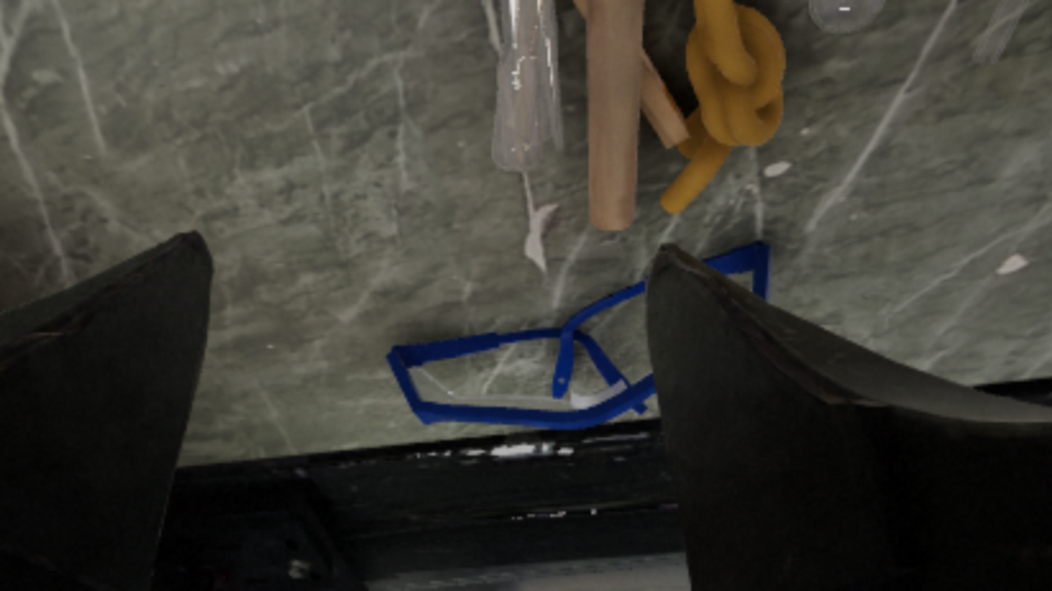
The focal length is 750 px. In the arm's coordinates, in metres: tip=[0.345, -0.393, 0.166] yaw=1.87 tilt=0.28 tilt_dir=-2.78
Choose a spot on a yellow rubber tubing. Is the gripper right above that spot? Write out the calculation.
Yellow rubber tubing: pixel (725, 57)
Where the gripper would land: (452, 5)
Gap right in the image: about 0.075 m
Gap up in the image: about -0.003 m
Image right, in the arm's axes = (cos(yaw), sin(yaw)) = (cos(1.87), sin(1.87)) = (-0.295, 0.956)
Image up, in the arm's axes = (-sin(yaw), cos(yaw)) = (-0.956, -0.295)
Move = gap right * image right + gap up * image up = 0.075 * (-0.295, 0.956) + (-0.003) * (-0.956, -0.295) = (-0.019, 0.073) m
Target = tip + move = (0.345, -0.393) + (-0.019, 0.073) = (0.326, -0.320) m
Distance to move = sqrt((-0.019)^2 + 0.073^2) = 0.075 m
Lined up (within 0.02 m)? 0.075 >= 0.02, so no
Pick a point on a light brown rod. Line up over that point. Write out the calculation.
Light brown rod: pixel (615, 90)
Where the gripper would land: (452, 5)
Gap right in the image: about 0.047 m
Gap up in the image: about -0.011 m
Image right, in the arm's axes = (cos(yaw), sin(yaw)) = (cos(1.87), sin(1.87)) = (-0.295, 0.956)
Image up, in the arm's axes = (-sin(yaw), cos(yaw)) = (-0.956, -0.295)
Move = gap right * image right + gap up * image up = 0.047 * (-0.295, 0.956) + (-0.011) * (-0.956, -0.295) = (-0.003, 0.048) m
Target = tip + move = (0.345, -0.393) + (-0.003, 0.048) = (0.342, -0.345) m
Distance to move = sqrt((-0.003)^2 + 0.048^2) = 0.048 m
Lined up already (within 0.02 m)? 0.048 >= 0.02, so no
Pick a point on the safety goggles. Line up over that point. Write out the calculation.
Safety goggles: pixel (510, 413)
Where the gripper would land: (452, 5)
Gap right in the image: about 0.022 m
Gap up in the image: about -0.125 m
Image right, in the arm's axes = (cos(yaw), sin(yaw)) = (cos(1.87), sin(1.87)) = (-0.295, 0.956)
Image up, in the arm's axes = (-sin(yaw), cos(yaw)) = (-0.956, -0.295)
Move = gap right * image right + gap up * image up = 0.022 * (-0.295, 0.956) + (-0.125) * (-0.956, -0.295) = (0.113, 0.058) m
Target = tip + move = (0.345, -0.393) + (0.113, 0.058) = (0.458, -0.335) m
Distance to move = sqrt(0.113^2 + 0.058^2) = 0.127 m
Lined up already (within 0.02 m)? 0.127 >= 0.02, so no
